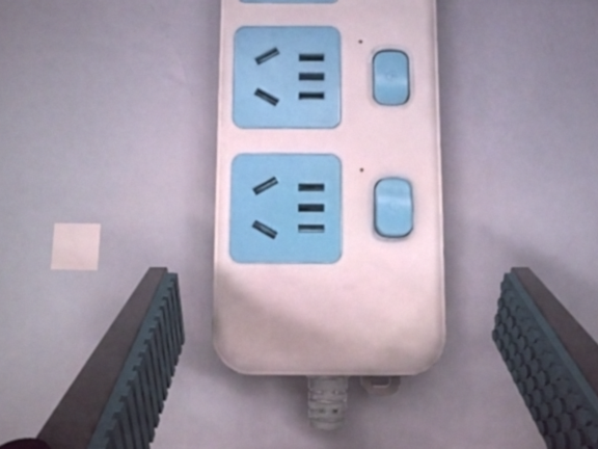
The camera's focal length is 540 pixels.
**camera-to-white power strip at (343, 166) minus camera-to-spot at pixel (138, 447)? (Unit: cm)**
5.7 cm

**Which sits closer to the camera, the spot at pixel (165, 376) or the spot at pixel (348, 131), in this frame?**
the spot at pixel (165, 376)

**Less than 7.7 cm between the lens and the spot at pixel (284, 148)? Write 1 for yes and 0 for no.**
0

**what is distance of the spot at pixel (150, 364) to the camera
(Unit: cm)**
11.8 cm

**dist the white power strip at (343, 166) to the spot at pixel (165, 376)? (Unit: cm)**
8.0 cm

**depth of the spot at pixel (237, 58)
(Unit: cm)**
17.2 cm

**Distance from camera to the spot at pixel (364, 326): does it exceed 22 cm? Write 1 for yes and 0 for no.**
0

**I want to know how far the spot at pixel (348, 131) is from the spot at pixel (150, 364). (Unit: cm)**
9.1 cm

